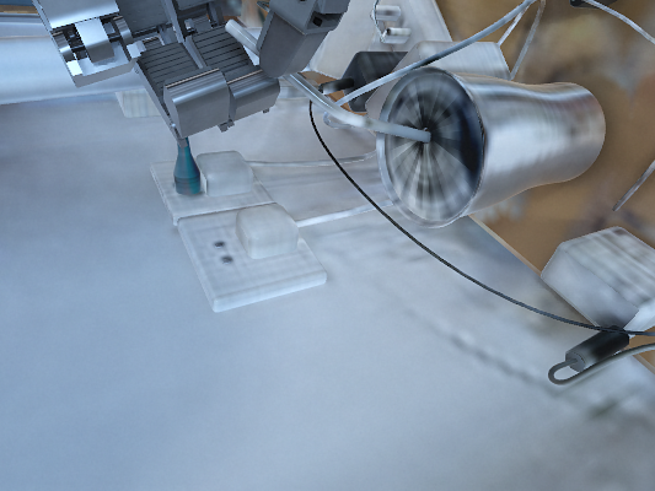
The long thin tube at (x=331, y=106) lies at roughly 210 mm from the camera.
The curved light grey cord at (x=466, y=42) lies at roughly 225 mm from the camera.
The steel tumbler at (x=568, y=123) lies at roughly 248 mm from the camera.
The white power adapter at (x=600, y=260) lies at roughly 238 mm from the camera.
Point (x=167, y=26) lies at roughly 218 mm from the camera.
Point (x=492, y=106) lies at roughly 212 mm from the camera.
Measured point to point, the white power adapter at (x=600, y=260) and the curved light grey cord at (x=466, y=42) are 137 mm apart.
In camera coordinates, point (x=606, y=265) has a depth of 236 mm.
